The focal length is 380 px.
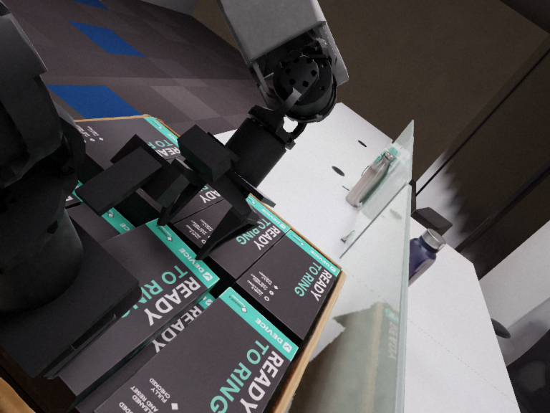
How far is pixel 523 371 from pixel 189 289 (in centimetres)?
173.2

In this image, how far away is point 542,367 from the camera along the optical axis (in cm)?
152.9

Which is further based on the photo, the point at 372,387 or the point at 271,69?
the point at 271,69

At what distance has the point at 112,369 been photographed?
0.303 meters

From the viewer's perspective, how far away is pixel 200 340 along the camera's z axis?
1.179 ft

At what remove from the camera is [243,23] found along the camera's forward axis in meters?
0.377

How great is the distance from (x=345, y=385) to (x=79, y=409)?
252mm

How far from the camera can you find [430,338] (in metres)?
1.043

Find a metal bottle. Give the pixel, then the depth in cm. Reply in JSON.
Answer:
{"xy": [362, 192], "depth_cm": 147.8}

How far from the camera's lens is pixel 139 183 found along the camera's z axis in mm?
228

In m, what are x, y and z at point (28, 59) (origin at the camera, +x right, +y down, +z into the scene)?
(-0.065, -0.039, 0.099)

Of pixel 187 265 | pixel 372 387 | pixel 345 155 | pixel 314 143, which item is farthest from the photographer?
pixel 345 155

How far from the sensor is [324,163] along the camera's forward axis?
69.15 inches

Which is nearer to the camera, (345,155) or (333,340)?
(333,340)

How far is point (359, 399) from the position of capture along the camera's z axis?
1.127ft

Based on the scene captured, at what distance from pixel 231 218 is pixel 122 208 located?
0.646 feet

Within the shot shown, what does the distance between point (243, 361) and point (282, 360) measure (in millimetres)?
50

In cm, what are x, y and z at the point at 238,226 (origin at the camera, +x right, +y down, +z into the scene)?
(-3.7, 2.1, 38.1)
